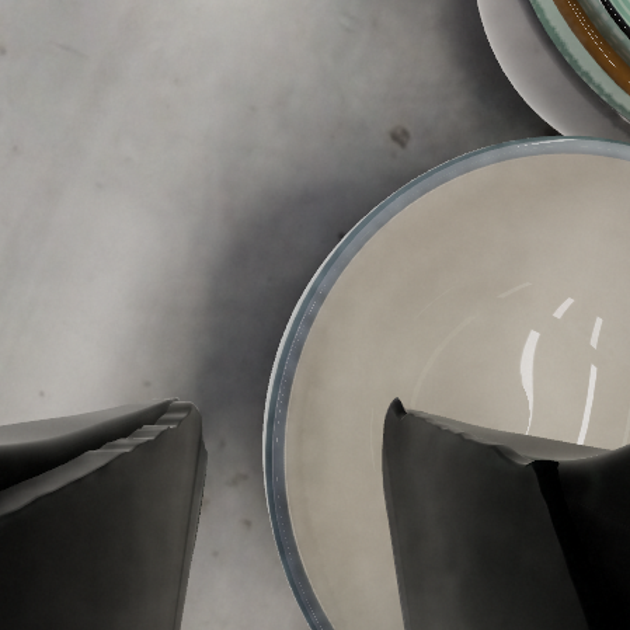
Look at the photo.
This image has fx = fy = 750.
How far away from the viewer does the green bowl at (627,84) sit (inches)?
5.0
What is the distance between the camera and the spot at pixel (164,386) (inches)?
7.3
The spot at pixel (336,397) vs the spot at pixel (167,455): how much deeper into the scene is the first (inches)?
3.2
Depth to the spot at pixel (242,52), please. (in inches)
7.5
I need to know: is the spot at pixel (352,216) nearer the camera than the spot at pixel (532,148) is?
no
